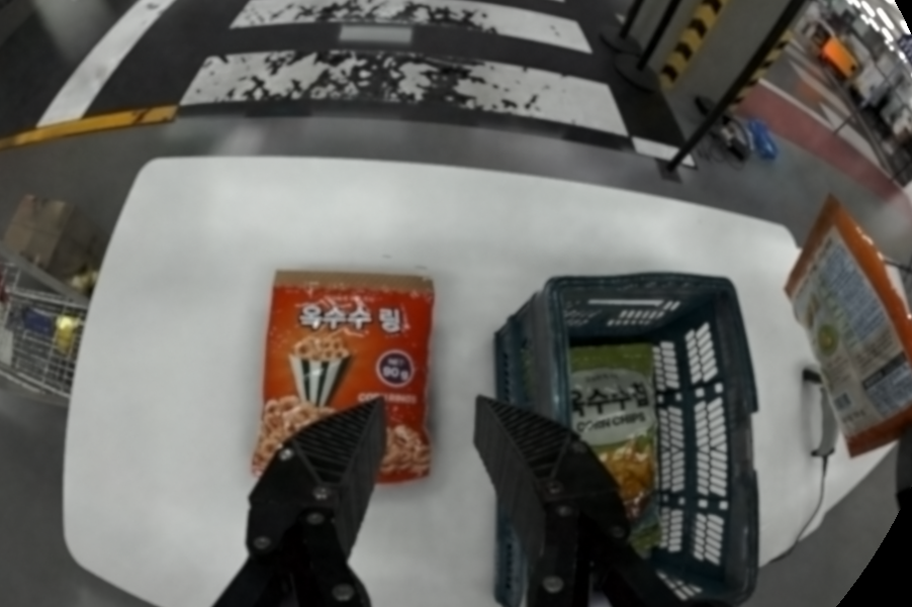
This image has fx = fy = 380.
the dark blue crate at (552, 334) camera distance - 8.8 inches
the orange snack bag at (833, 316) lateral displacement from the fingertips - right: 14.4 inches
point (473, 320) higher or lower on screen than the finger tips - higher
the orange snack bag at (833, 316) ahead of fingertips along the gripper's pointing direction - 0.9 inches
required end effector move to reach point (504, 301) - right: 3.6 inches, up: 0.8 inches, forward: 9.9 inches
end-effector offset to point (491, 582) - right: 2.8 inches, down: 10.2 inches, forward: 4.5 inches
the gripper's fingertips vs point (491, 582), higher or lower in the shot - higher
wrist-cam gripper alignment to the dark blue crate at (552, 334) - right: 3.1 inches, up: 0.9 inches
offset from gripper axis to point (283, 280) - left: 5.5 inches, up: 1.9 inches
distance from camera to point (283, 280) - 14.2 inches
